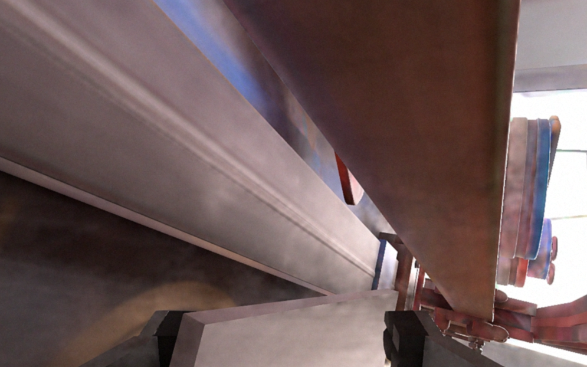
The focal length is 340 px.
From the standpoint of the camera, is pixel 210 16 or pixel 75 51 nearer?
pixel 75 51

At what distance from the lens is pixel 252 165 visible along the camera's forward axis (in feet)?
0.60

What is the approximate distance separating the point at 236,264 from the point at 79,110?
6.30 inches

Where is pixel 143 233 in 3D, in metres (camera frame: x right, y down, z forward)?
(-0.078, 0.026, 0.176)

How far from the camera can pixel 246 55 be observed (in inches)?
9.07

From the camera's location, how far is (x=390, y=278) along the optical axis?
0.42 m

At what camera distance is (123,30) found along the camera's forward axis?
117 millimetres

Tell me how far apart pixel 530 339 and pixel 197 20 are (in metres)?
0.47

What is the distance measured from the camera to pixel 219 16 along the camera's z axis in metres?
0.21

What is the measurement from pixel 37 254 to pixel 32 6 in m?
0.09

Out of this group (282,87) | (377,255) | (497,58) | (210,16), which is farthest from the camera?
(377,255)

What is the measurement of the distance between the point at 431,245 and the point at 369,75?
120mm

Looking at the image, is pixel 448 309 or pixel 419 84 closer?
pixel 419 84

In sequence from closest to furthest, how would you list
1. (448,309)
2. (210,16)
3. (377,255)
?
(210,16)
(377,255)
(448,309)

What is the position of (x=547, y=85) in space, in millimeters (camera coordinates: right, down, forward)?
(1084, -417, 1458)

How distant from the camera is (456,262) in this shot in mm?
177

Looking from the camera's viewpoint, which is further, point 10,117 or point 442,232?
point 442,232

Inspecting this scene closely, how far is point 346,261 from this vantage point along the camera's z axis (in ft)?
1.01

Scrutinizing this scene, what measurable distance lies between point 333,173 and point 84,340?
260 millimetres

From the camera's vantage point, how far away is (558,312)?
330 millimetres

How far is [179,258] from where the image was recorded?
0.647 feet

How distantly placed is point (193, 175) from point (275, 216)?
70mm

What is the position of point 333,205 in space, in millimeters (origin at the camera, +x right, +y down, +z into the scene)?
(32, 17, 274)
